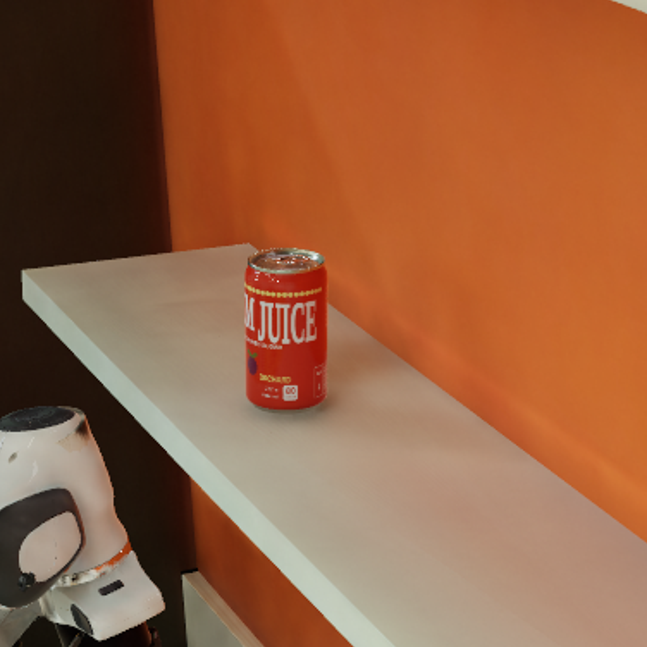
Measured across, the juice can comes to 6 centimetres.
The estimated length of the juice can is 12 centimetres.
